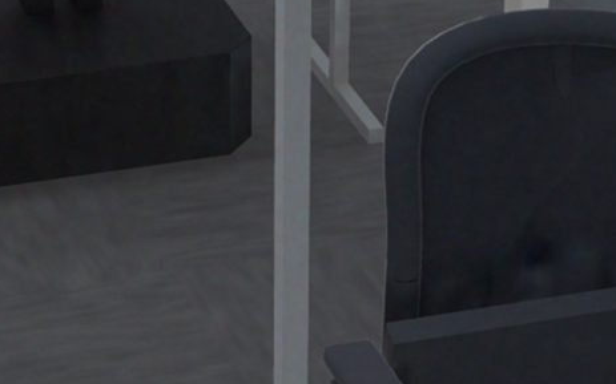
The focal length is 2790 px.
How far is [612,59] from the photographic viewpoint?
126.67 inches

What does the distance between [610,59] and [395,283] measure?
0.36m

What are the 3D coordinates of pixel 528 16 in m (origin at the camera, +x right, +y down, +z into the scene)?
(0.248, -0.198, 3.145)

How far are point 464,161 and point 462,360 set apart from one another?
227 mm

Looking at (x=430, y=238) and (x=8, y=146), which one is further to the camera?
(x=8, y=146)

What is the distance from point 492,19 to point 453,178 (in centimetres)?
19.2

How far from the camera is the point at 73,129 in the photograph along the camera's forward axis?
504.1 centimetres

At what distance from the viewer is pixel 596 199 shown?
3276mm

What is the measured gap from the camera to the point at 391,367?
10.334 ft

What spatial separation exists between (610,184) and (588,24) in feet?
0.68

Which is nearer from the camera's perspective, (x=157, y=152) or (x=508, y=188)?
(x=508, y=188)

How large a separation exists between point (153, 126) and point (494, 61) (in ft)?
6.56

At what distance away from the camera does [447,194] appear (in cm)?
319.1

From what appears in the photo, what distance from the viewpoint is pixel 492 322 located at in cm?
317.6

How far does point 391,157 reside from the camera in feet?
10.23

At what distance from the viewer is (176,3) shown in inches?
207.29

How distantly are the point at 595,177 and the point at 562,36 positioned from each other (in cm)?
19.2

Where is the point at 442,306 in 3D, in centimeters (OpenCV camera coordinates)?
(15.6, 13.3, 324.7)

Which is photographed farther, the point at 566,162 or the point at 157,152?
the point at 157,152

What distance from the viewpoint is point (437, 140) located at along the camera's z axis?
3.15 metres

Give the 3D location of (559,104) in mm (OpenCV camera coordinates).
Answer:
(290, -101, 3223)
